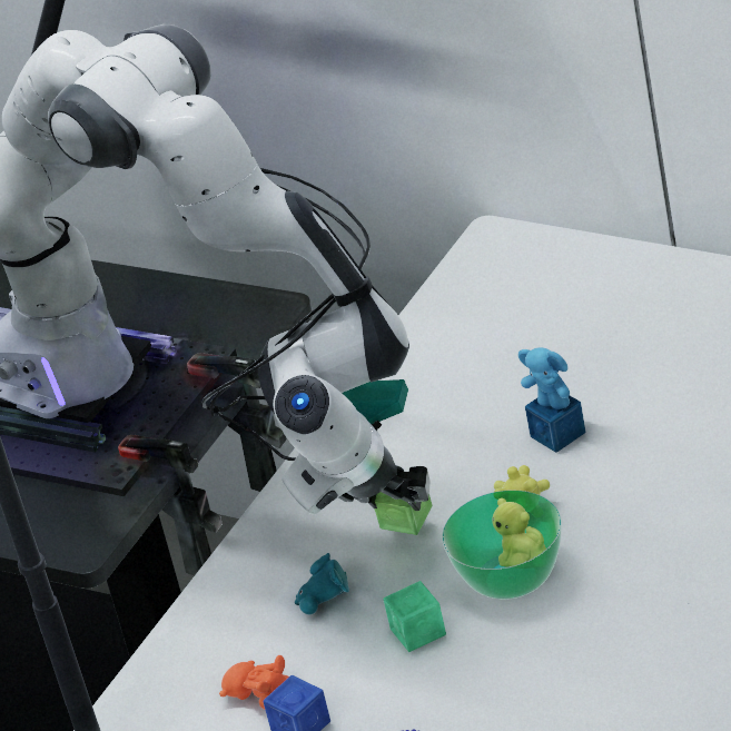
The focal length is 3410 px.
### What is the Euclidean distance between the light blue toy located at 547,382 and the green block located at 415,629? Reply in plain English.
Approximately 1.4ft.

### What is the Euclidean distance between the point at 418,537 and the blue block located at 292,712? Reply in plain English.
Approximately 1.3ft.

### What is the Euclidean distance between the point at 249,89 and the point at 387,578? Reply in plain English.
Approximately 3.2ft.

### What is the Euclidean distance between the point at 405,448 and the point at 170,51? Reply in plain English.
Approximately 2.4ft.

